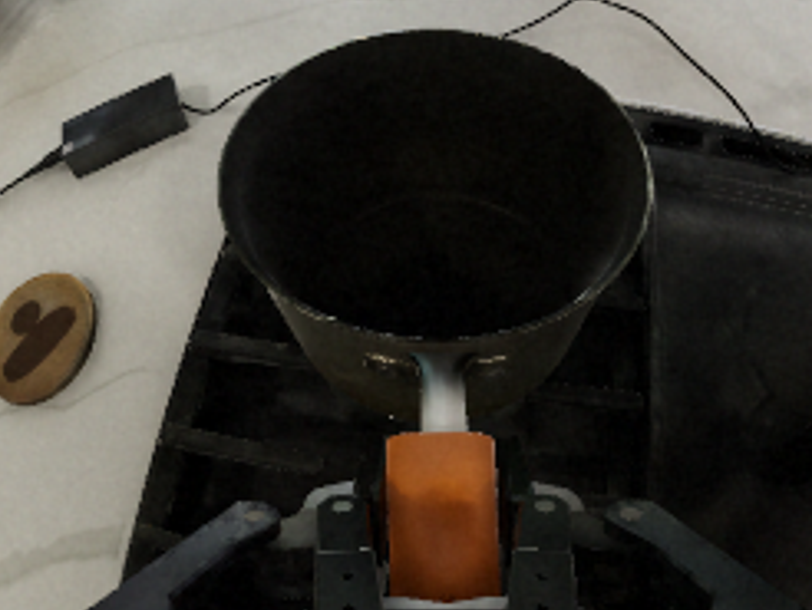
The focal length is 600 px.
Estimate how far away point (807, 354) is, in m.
0.32
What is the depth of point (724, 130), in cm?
39.8
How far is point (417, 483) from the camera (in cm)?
14.3
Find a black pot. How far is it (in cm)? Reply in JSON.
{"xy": [447, 199], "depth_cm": 35.0}
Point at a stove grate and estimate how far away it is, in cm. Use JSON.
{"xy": [209, 337], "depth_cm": 32.4}
